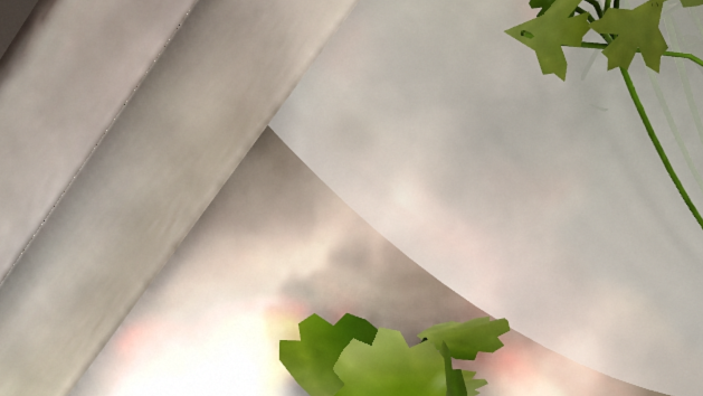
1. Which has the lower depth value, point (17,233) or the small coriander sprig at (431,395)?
point (17,233)
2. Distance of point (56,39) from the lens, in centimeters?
11.5
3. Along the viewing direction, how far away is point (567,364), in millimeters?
184
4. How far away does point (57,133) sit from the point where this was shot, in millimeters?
120
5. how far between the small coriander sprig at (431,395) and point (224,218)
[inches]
1.8
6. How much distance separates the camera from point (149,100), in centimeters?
13.0
